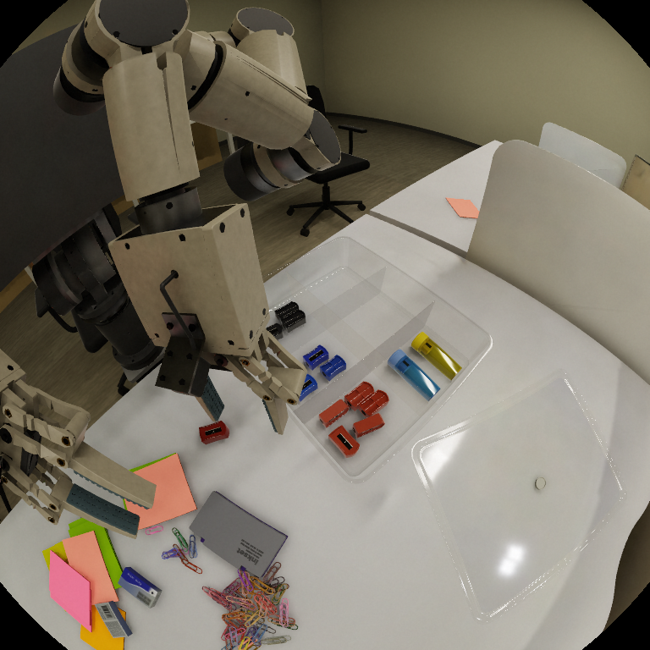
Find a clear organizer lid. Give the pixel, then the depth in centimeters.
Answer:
(478, 479), 26.8 centimeters

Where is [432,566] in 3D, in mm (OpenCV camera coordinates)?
(115, 259, 214)

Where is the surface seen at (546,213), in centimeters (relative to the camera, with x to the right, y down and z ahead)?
(35.7, -18.0, 33.9)

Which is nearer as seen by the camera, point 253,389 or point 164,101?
point 164,101

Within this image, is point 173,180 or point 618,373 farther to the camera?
point 618,373

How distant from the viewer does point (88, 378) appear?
126.6 cm

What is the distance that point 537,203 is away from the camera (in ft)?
1.121

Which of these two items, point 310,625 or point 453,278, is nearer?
point 310,625

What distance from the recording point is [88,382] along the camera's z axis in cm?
125.2

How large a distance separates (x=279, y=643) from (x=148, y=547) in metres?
0.189

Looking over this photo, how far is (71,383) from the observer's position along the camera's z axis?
48.84 inches

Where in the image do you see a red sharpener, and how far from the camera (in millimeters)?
(363, 393), 340 millimeters

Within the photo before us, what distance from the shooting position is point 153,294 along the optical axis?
0.149m

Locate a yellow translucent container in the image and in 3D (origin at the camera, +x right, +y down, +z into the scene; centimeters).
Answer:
(429, 349), at (13.8, 3.2, 36.0)

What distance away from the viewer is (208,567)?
0.218 metres

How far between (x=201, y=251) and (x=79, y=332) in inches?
47.42

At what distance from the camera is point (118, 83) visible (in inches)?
2.79

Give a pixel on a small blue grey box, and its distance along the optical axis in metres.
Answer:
(139,585), 0.179 metres

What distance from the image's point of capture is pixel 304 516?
261 mm

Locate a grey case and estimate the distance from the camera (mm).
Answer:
[261, 539], 234 mm

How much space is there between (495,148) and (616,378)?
1.326 metres

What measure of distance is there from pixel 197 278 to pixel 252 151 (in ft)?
0.812
